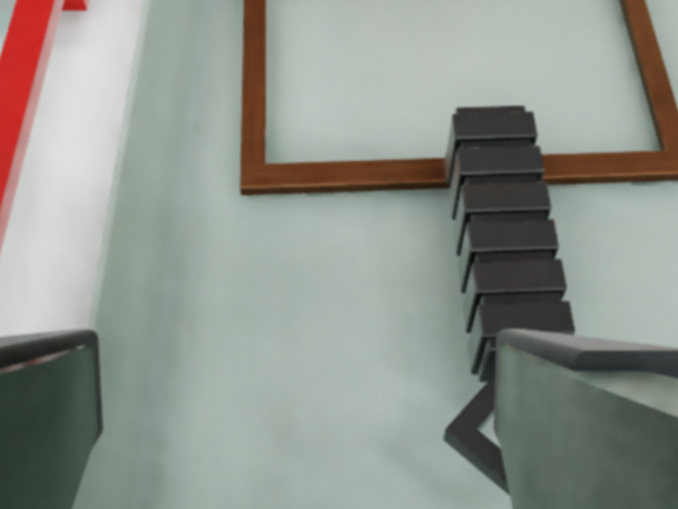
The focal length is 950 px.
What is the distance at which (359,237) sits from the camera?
0.187m

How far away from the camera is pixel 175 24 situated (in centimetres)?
20.4

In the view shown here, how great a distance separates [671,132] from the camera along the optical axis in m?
0.195

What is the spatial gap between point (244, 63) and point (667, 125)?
9.1 cm

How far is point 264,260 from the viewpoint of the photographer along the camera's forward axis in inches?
7.24

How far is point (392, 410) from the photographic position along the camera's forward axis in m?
0.168

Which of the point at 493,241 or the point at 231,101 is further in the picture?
the point at 231,101

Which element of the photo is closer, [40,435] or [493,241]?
[40,435]

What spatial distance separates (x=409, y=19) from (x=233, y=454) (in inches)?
4.31

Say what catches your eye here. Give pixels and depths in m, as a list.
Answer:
- black utensil (498, 267): 0.145 m

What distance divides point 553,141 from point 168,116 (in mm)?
80

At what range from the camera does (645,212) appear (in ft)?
0.622

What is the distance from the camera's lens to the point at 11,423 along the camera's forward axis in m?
0.081

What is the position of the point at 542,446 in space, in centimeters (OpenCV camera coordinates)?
(1.8, 1.7, 8.3)

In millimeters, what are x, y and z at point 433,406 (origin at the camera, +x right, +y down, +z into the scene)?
(17, 27, 168)

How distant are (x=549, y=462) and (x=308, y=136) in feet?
0.421

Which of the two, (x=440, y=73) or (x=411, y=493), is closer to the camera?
(x=411, y=493)

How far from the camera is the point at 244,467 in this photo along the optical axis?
162 millimetres
